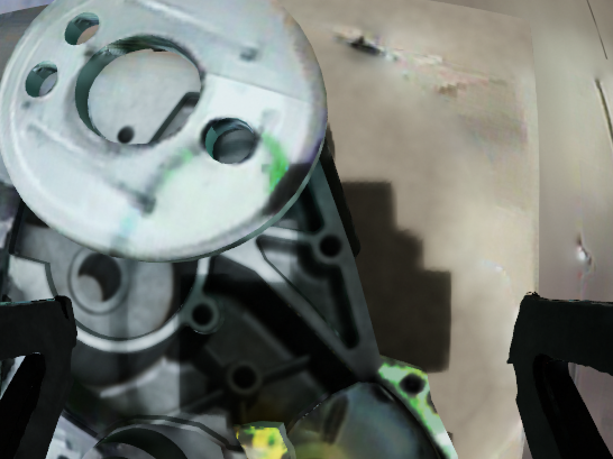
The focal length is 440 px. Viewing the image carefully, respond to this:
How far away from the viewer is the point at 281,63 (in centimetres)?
20.0

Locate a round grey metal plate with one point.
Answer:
(166,208)

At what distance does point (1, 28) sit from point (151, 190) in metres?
0.346

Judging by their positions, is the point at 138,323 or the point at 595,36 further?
the point at 595,36

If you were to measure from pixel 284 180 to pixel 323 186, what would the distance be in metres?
0.024

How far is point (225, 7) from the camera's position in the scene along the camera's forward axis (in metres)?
0.205

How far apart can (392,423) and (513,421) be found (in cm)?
14.5

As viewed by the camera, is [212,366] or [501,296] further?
[501,296]

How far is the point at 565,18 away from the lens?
621mm

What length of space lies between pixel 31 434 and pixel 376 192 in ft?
0.918

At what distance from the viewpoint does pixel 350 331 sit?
0.203 meters

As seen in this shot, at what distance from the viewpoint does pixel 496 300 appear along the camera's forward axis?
0.303 m

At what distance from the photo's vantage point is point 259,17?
203 millimetres

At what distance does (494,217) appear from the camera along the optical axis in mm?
311

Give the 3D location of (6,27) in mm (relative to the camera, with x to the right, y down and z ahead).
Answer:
(-309, -212, 345)

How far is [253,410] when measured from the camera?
0.199 m

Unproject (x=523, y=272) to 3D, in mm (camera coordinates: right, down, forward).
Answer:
(166, 31, 305)

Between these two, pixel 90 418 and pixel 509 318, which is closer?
pixel 90 418
